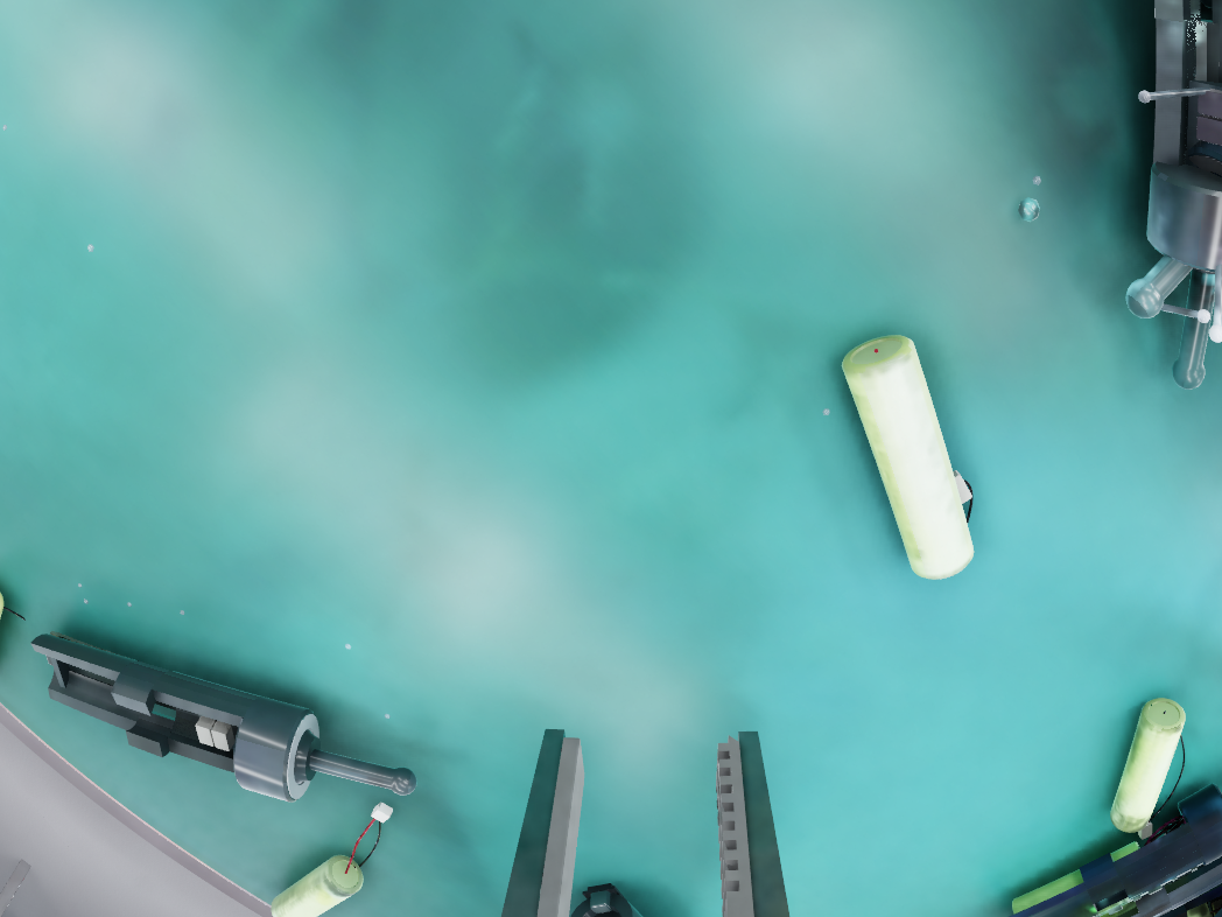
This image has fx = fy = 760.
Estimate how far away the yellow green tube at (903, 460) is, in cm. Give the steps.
Actual span ≈ 1.4 cm
Edge pixels: (879, 469), (945, 446)
Apparent span = √((945 − 879)² + (469 − 446)²) = 70 px
Distance from the camera = focal length × actual span / apparent span = 760 × 1.4 / 70 = 15.2 cm
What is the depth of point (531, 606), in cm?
17.3
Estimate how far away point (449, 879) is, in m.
0.224
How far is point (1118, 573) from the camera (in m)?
0.172
